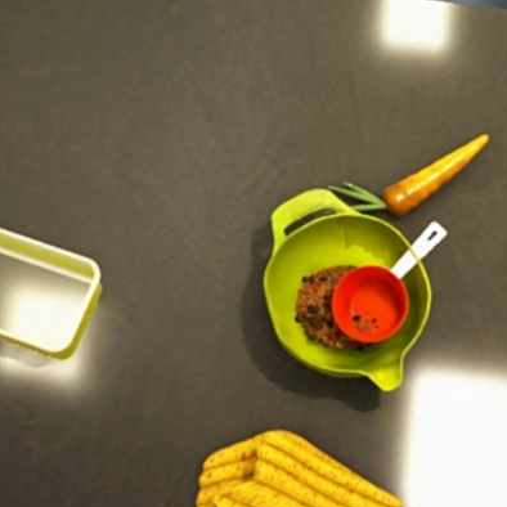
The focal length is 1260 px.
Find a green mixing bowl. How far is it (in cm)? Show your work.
Position in the image: (349, 227)
Opposite edges: (270, 259), (425, 322)
Size in the image = sqrt((425 - 270)^2 + (322 - 259)^2) = 167 px
Actual size: about 18.9 cm
Depth = focal length * actual size / size in the image = 1260 * 18.9 / 167 = 142.6 cm
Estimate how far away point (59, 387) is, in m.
1.448
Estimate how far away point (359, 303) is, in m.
1.458
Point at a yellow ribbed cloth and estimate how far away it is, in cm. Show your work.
Position in the image: (250, 490)
Opposite edges: (195, 499), (402, 505)
Size in the image = sqrt((402 - 195)^2 + (505 - 499)^2) = 207 px
Actual size: about 22.6 cm
Depth = focal length * actual size / size in the image = 1260 * 22.6 / 207 = 137.6 cm
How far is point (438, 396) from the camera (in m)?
1.435
